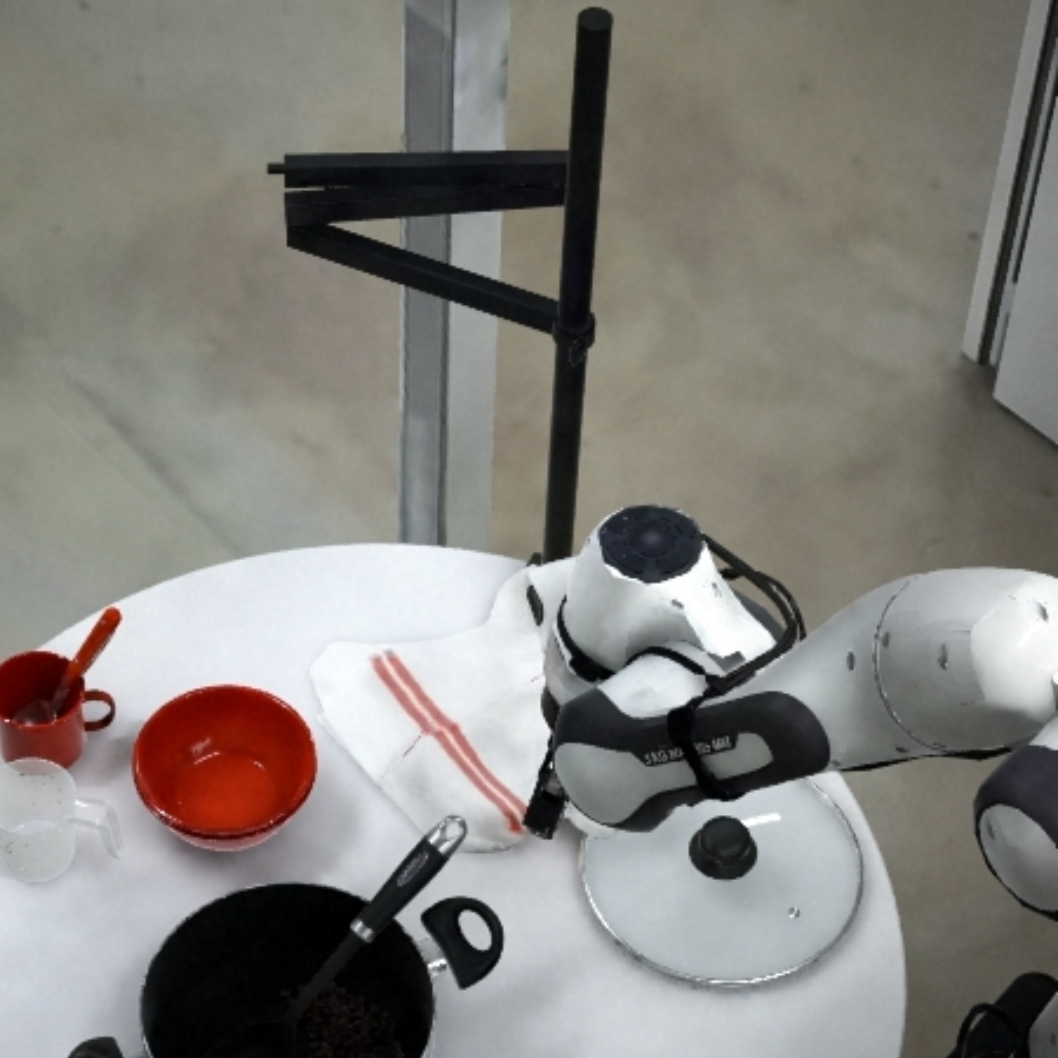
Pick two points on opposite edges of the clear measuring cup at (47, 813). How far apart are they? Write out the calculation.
Real span ~ 10.1 cm
Edges: (25, 759), (69, 864)
Apparent span = sqrt((69 - 25)**2 + (864 - 759)**2) = 114 px
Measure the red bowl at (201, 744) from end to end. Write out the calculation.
Real span ~ 16.4 cm
Edges: (131, 759), (317, 759)
Apparent span = 317 - 131 = 186 px
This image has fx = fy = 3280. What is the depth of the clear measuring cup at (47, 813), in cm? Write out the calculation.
Depth = focal length * real span / apparent span = 3280 * 10.1 / 114 = 290.6 cm
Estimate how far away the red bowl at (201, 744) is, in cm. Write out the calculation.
Depth = focal length * real span / apparent span = 3280 * 16.4 / 186 = 289.2 cm
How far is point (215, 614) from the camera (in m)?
3.084
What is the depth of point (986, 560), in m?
4.061
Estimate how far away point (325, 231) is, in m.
2.859
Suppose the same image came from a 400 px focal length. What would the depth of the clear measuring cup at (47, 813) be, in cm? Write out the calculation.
Depth = focal length * real span / apparent span = 400 * 10.1 / 114 = 35.4 cm
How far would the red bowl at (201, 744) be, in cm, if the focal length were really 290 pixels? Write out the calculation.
Depth = focal length * real span / apparent span = 290 * 16.4 / 186 = 25.6 cm
